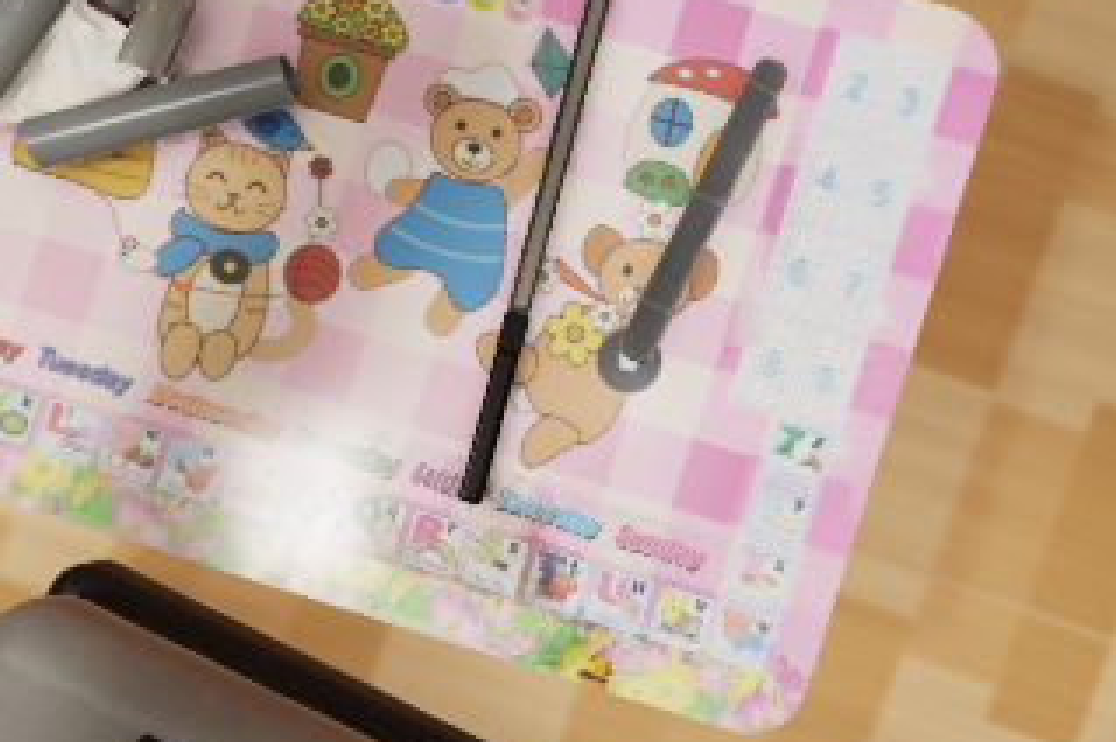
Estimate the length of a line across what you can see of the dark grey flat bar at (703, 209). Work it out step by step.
Physical span: about 18.2 cm
Edge pixels: (630, 360), (777, 60)
Span in pixels = sqrt((777 - 630)^2 + (360 - 60)^2) = 334 px
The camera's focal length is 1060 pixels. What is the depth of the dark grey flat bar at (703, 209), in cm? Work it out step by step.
Distance from the camera = focal length * physical span / span in pixels = 1060 * 18.2 / 334 = 57.8 cm
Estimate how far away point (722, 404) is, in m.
0.577
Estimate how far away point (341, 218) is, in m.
0.579
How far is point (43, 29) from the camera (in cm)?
56.2
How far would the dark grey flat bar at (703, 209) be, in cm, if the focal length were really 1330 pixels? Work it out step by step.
Distance from the camera = focal length * physical span / span in pixels = 1330 * 18.2 / 334 = 72.5 cm
